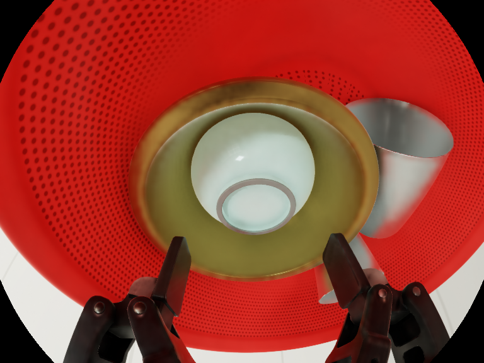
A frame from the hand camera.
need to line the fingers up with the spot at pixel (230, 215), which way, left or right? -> left
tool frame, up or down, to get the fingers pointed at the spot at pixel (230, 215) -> down
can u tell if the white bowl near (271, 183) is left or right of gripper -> right
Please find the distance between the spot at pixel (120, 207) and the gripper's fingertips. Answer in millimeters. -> 105 millimeters
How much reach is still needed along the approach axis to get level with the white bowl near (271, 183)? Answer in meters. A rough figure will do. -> 0.03 meters
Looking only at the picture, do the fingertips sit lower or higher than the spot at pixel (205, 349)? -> higher
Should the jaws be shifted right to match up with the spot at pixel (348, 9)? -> yes
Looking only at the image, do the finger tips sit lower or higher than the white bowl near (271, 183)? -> lower
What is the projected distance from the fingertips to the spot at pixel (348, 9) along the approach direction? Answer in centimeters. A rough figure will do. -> 4 centimeters
